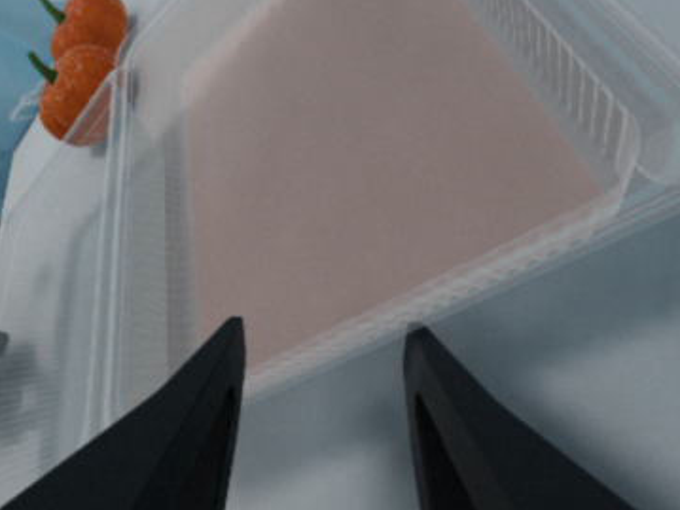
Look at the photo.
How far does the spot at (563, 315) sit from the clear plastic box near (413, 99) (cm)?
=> 8.6 centimeters
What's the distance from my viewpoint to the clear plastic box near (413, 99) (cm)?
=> 16.3 centimeters
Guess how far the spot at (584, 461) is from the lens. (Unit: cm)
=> 11.3 centimeters
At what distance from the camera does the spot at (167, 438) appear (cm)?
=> 6.4 centimeters
